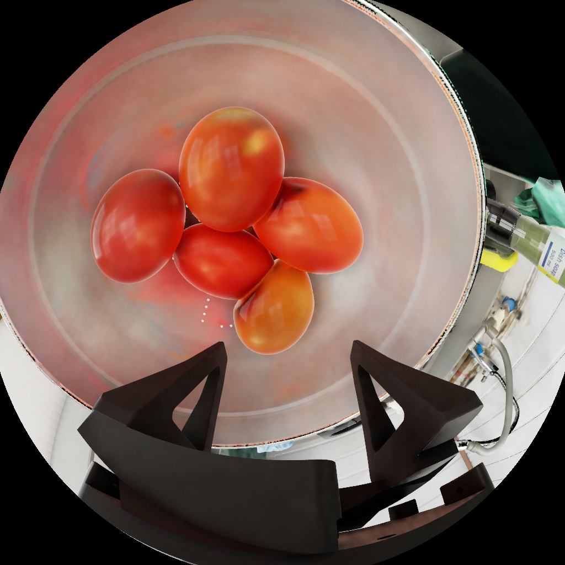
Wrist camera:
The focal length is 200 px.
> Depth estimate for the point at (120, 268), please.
8.3 centimeters
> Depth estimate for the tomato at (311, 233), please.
10.2 centimeters
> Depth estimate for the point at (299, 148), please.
10.8 centimeters
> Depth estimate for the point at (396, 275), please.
11.7 centimeters
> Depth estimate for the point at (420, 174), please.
6.4 centimeters
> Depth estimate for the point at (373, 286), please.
14.0 centimeters
